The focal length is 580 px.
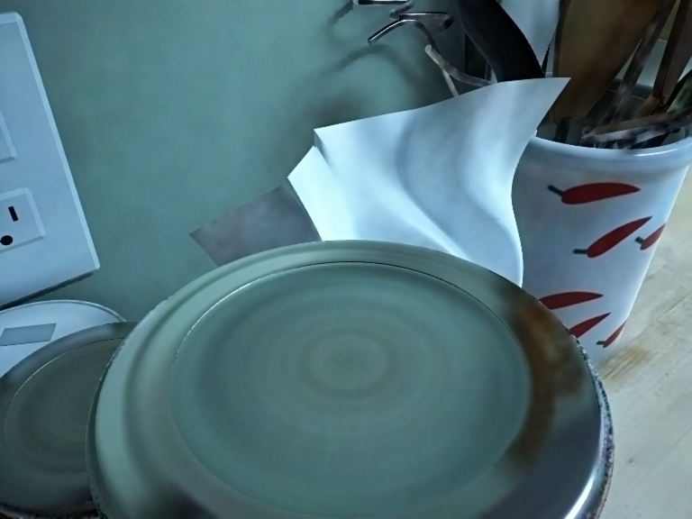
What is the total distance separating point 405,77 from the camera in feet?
1.207

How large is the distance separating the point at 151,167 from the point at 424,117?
0.146 meters

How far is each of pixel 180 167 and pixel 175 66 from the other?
0.165 ft

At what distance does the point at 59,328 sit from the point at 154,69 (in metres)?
0.122

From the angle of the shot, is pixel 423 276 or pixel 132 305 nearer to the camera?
pixel 423 276

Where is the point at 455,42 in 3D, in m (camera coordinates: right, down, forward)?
(0.072, -0.142, 0.382)

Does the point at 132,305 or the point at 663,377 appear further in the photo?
the point at 663,377

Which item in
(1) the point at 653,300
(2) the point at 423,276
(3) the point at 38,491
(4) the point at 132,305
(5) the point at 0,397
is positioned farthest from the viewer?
(1) the point at 653,300

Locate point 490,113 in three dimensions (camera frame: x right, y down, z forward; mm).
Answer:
(50, -50, 201)

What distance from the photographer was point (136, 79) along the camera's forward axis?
0.262 m

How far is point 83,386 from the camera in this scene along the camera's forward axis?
0.510 ft

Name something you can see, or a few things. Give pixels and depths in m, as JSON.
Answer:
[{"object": "metal wire utensil", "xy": [448, 16], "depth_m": 0.286}]

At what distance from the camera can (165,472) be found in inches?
2.39

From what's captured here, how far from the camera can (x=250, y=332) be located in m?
0.080

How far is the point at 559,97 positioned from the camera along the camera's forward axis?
0.391 metres

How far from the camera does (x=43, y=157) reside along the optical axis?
0.809ft

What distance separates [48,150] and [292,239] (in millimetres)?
120

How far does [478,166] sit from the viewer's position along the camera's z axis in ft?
0.717
